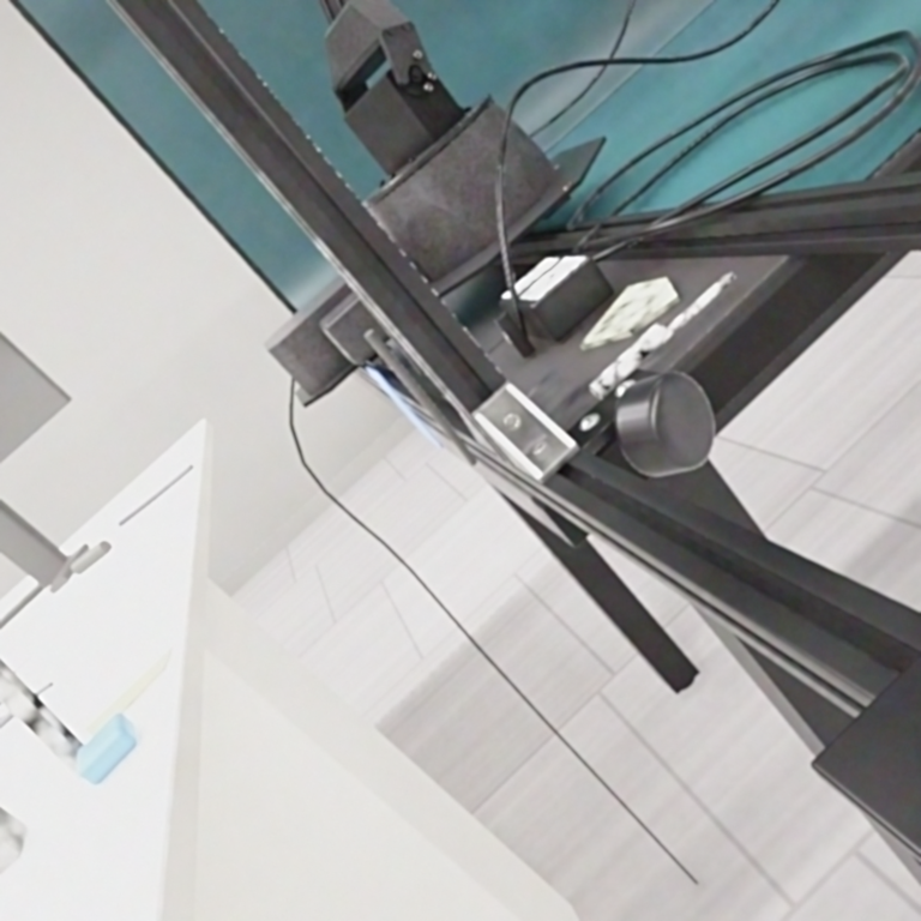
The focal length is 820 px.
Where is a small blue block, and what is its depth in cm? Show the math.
Position in the image: (94, 764)
Endpoints: (79, 776), (134, 722)
Span in pixels = √((134 − 79)² + (776 − 722)²) = 77 px
Actual span ≈ 4.3 cm
Distance from the camera = focal length × actual span / span in pixels = 820 × 4.3 / 77 = 45.8 cm
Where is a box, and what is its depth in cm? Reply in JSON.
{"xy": [567, 289], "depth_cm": 45.2}
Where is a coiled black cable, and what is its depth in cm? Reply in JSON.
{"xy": [739, 96], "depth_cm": 55.5}
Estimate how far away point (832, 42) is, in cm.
54.8
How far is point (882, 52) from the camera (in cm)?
46.7
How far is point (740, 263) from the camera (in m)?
0.382
